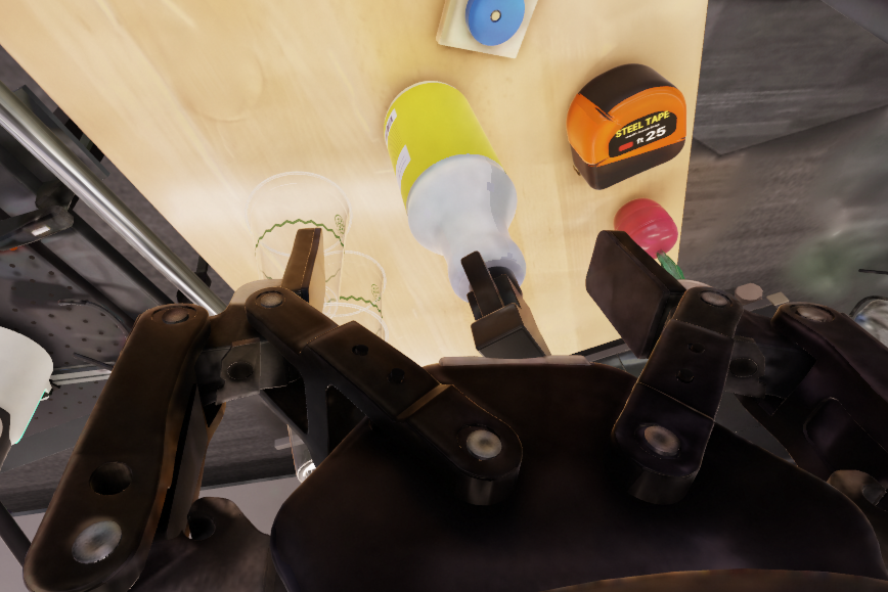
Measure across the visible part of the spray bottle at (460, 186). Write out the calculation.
Actual size: about 6.4 cm
Edges: (404, 204), (505, 172)
Apparent size = sqrt((505 - 404)^2 + (204 - 172)^2) = 106 px
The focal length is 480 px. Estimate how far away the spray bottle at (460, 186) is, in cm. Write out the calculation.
Distance from the camera = focal length * actual size / apparent size = 480 * 6.4 / 106 = 29.0 cm
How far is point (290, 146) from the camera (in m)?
0.380
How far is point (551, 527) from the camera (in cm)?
6.4
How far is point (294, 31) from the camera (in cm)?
32.1
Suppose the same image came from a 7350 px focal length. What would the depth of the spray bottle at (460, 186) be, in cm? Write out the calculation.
Distance from the camera = focal length * actual size / apparent size = 7350 * 6.4 / 106 = 443.8 cm
